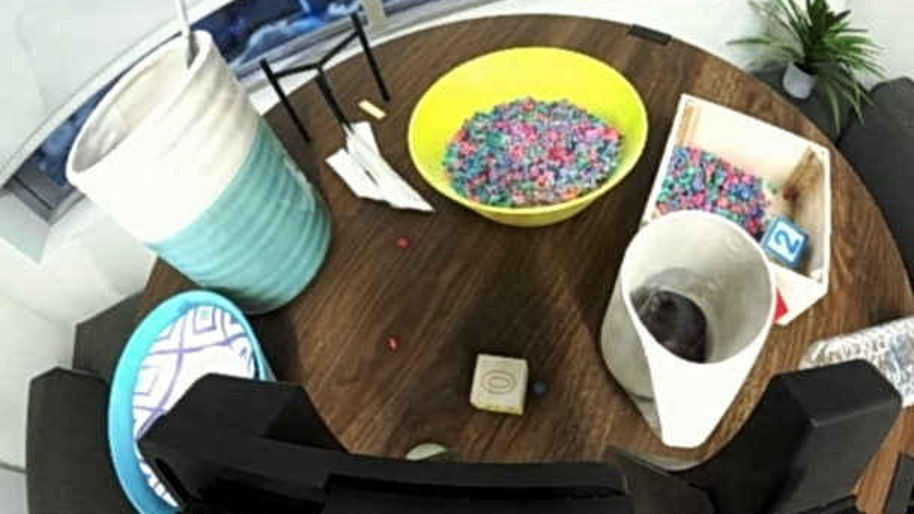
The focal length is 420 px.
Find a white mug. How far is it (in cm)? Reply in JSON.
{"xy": [732, 293], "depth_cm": 21.7}
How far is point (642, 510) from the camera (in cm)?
9.3
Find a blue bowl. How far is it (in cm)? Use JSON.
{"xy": [127, 471], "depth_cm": 19.0}
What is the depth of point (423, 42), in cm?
47.7
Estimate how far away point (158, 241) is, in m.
0.21
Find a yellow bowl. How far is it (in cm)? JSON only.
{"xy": [573, 84], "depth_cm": 34.2}
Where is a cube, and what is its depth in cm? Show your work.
Position in the image: (489, 382)
Endpoints: (495, 410), (503, 357)
Apparent size = √((503 − 495)² + (410 − 357)²) = 54 px
Real size ≈ 3.2 cm
Distance = focal length × real size / apparent size = 420 × 3.2 / 54 = 24.9 cm
